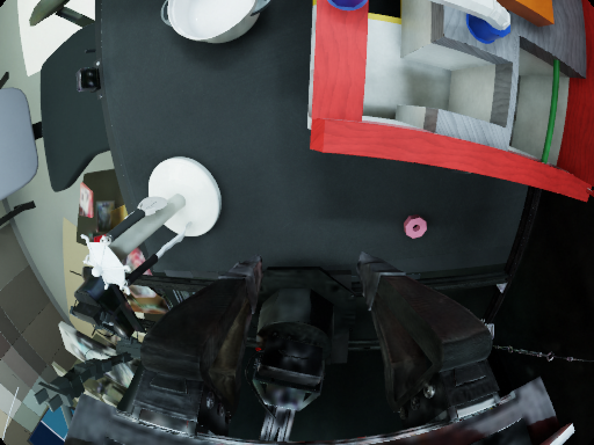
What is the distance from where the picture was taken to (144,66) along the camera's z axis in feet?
0.951

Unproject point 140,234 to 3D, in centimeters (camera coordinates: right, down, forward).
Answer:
(-19.2, 1.5, 27.0)

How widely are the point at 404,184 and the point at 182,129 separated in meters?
0.338

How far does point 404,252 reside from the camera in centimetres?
39.1

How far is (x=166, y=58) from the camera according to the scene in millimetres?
284

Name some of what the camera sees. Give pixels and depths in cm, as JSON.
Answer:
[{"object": "pink ring", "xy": [419, 230], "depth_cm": 35.6}, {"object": "toy serving spoon", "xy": [153, 260], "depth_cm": 27.8}, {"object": "toy kitchen utensil", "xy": [156, 204], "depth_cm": 28.4}]

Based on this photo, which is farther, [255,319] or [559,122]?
[255,319]

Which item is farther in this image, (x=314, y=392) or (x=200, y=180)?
(x=200, y=180)

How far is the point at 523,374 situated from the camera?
28.0 cm

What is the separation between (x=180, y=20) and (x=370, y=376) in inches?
28.43

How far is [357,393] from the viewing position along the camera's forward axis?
439 mm

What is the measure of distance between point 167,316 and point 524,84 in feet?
1.179

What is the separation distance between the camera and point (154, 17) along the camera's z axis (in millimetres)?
251

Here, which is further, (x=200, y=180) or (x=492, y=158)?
(x=200, y=180)

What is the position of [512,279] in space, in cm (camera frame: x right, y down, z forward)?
(43.8, 11.7, 37.3)

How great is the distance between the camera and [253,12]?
215 mm

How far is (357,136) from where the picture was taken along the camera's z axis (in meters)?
0.138

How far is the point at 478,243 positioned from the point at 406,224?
162 millimetres
